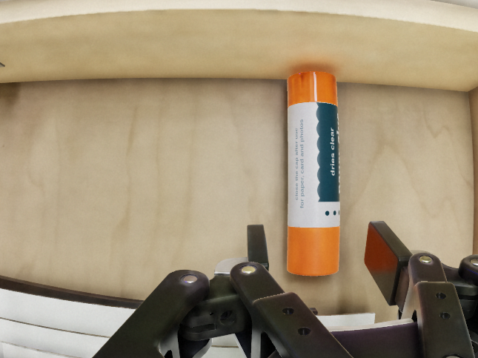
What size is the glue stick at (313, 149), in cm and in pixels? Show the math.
Real size ≈ 7.8 cm
Edge pixels: (313, 71), (313, 227)
Size in the image = 227 - 71 = 156 px
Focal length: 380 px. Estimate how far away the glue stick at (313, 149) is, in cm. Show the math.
Depth = focal length × real size / size in the image = 380 × 7.8 / 156 = 19.0 cm
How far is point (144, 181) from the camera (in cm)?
20.9
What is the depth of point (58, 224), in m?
0.206
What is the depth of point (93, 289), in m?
0.201
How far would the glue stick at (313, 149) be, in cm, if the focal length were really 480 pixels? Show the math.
Depth = focal length × real size / size in the image = 480 × 7.8 / 156 = 24.0 cm
